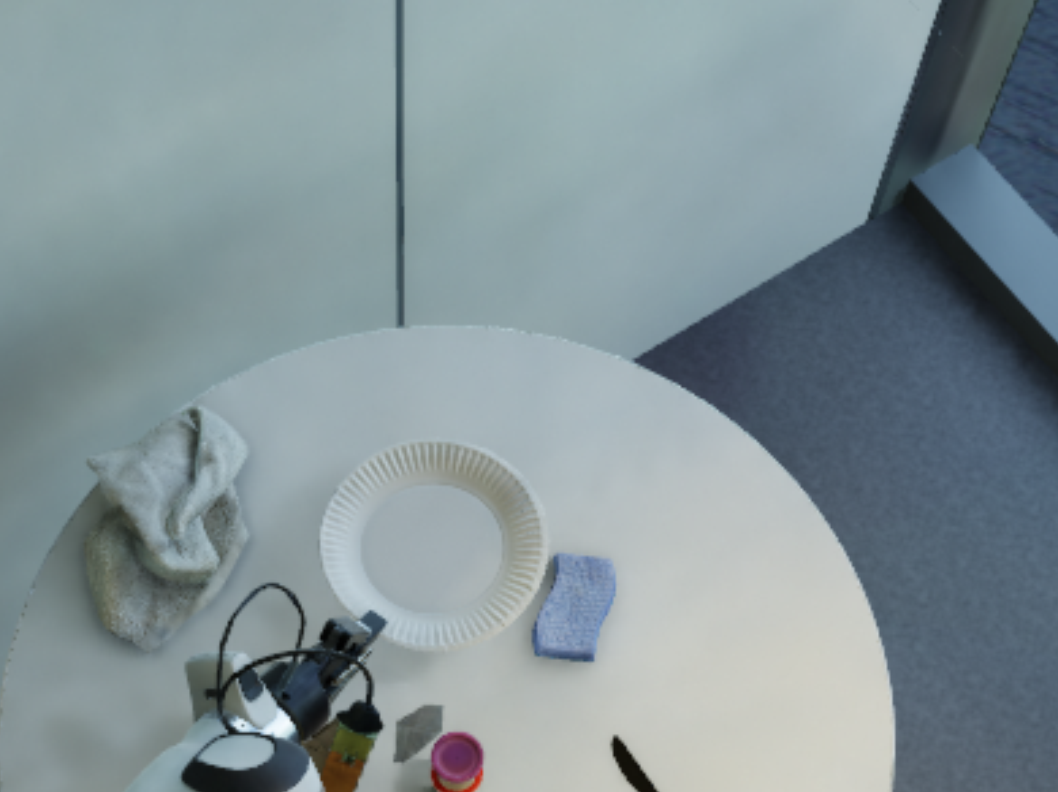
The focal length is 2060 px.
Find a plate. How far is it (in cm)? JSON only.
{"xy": [383, 543], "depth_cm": 202.8}
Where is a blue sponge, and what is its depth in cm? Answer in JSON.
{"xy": [568, 630], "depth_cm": 213.8}
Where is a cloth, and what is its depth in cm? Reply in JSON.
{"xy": [185, 478], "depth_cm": 214.5}
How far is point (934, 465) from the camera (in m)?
3.539
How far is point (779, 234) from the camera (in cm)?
353.9
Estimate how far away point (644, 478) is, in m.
2.248
